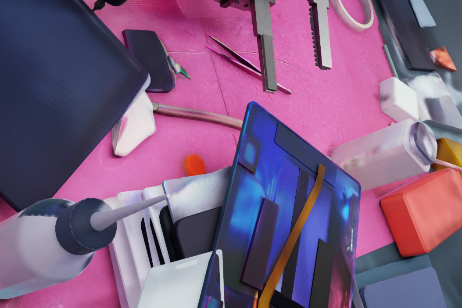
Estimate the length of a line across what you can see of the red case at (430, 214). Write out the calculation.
Real size ≈ 9.0 cm
Endpoints: (416, 180), (441, 242)
Size in pixels = √((441 - 416)² + (242 - 180)²) = 67 px
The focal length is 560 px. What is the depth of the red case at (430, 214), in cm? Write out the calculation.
Depth = focal length × real size / size in pixels = 560 × 9.0 / 67 = 75.2 cm
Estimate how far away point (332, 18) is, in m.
0.800
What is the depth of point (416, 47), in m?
0.938
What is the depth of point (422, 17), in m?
1.011
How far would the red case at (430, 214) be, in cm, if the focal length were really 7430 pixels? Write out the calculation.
Depth = focal length × real size / size in pixels = 7430 × 9.0 / 67 = 998.1 cm
